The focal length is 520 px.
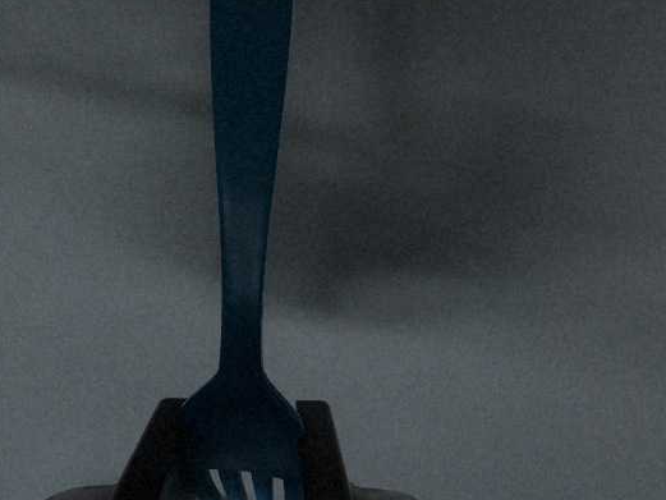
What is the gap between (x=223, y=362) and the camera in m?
0.09

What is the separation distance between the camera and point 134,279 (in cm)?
15.4

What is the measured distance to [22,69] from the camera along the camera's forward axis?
4.97 inches

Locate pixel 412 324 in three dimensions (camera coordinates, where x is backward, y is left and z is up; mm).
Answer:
(-167, -23, -23)

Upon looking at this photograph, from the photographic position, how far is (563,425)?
18.7 cm

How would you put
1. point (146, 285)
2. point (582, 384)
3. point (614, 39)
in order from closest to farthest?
point (614, 39), point (146, 285), point (582, 384)

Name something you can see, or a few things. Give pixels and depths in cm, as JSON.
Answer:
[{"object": "blue fork", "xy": [256, 437], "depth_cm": 9.2}]

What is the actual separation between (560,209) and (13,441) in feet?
0.65

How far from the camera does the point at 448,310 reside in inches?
6.50

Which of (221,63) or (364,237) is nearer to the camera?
(221,63)

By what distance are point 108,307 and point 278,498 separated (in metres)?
0.10

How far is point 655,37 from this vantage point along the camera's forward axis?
0.14 m

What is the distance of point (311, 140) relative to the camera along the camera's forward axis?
14.0cm

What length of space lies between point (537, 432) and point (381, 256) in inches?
3.43

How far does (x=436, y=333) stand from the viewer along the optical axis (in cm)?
16.9

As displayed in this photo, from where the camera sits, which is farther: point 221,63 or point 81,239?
point 81,239

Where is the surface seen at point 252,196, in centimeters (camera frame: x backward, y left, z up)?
(-8.0, 1.3, 0.8)

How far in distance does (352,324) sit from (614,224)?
7.9 cm
